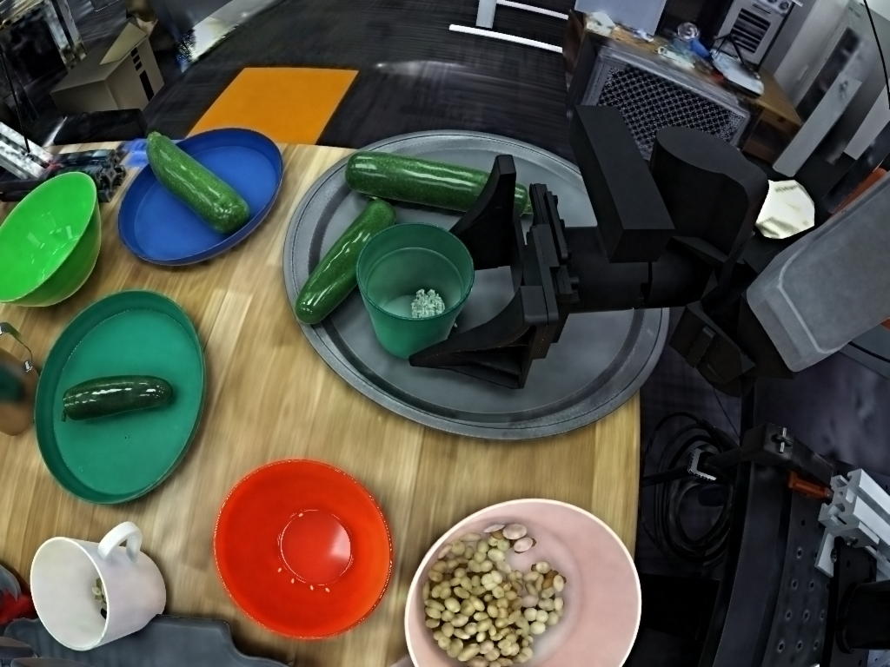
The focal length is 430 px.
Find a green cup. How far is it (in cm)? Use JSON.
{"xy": [395, 260], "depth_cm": 31.0}
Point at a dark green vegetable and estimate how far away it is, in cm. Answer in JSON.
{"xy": [119, 394], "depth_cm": 26.6}
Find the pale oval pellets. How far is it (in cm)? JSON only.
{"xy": [449, 598], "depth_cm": 24.2}
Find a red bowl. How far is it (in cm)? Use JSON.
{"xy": [315, 544], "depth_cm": 26.5}
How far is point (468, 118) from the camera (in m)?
1.567
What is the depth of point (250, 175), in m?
0.404
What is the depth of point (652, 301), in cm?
25.8
